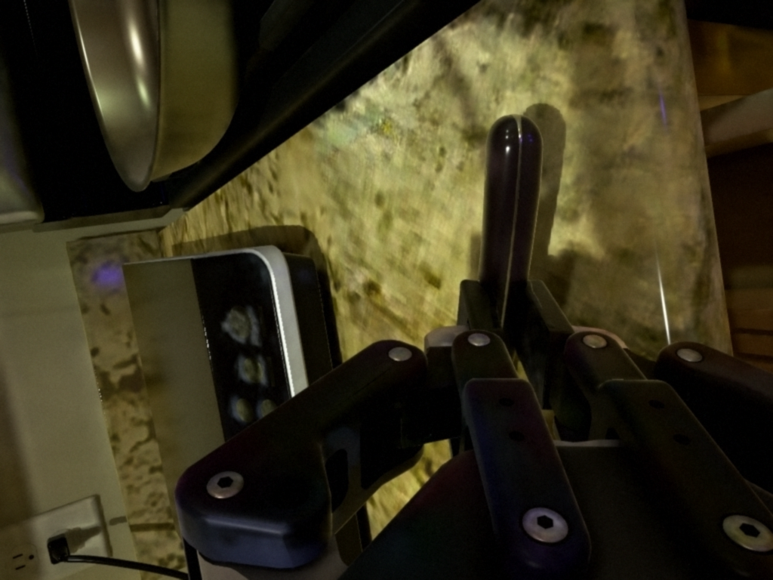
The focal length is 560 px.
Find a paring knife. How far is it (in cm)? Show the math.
Location: (506, 211)
Edges: (481, 236), (533, 239)
Size in the image = sqrt((533 - 481)^2 + (239 - 236)^2) = 52 px
Physical size: about 1.4 cm
Depth = focal length * physical size / size in the image = 560 * 1.4 / 52 = 15.1 cm
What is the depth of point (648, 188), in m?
0.147
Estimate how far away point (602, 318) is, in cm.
16.5
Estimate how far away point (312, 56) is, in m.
0.254
